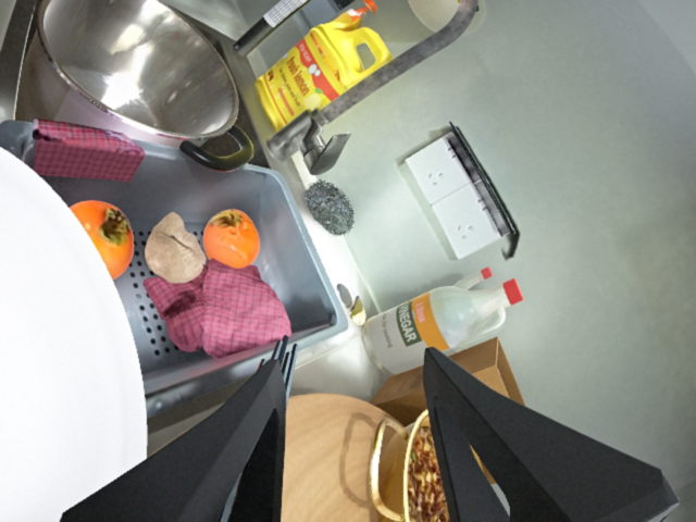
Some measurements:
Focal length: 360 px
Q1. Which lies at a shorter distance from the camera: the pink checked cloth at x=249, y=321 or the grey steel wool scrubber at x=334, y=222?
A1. The pink checked cloth

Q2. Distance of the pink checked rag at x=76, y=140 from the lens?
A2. 22.4 cm

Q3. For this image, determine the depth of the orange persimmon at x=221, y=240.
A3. 40.1 cm

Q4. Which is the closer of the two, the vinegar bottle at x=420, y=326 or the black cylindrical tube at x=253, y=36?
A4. The vinegar bottle

